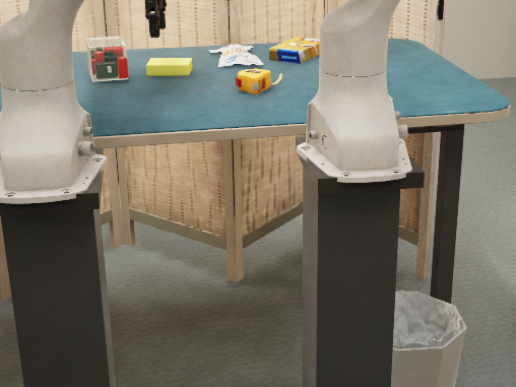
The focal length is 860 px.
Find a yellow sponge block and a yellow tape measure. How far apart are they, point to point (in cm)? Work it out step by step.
Yellow sponge block: pixel (151, 67), depth ≈ 197.6 cm
Yellow tape measure: pixel (255, 80), depth ≈ 182.6 cm
Offset across the image ≈ 25.1 cm
Depth offset = 197.6 − 182.6 = 15.0 cm
Distance = √(offset across the image² + depth offset²) = √(25.1² + 15.0²) = 29.2 cm
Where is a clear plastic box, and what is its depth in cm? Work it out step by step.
Location: (103, 52)
Edges: (88, 60), (126, 57)
Size in the image = √((126 − 88)² + (60 − 57)²) = 38 px
True size ≈ 8.4 cm
Depth = focal length × true size / size in the image = 860 × 8.4 / 38 = 190.1 cm
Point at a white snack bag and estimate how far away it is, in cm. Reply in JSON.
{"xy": [239, 53], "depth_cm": 207.4}
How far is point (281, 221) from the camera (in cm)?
269.9
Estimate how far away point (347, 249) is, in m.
1.459
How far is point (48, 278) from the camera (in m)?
1.382
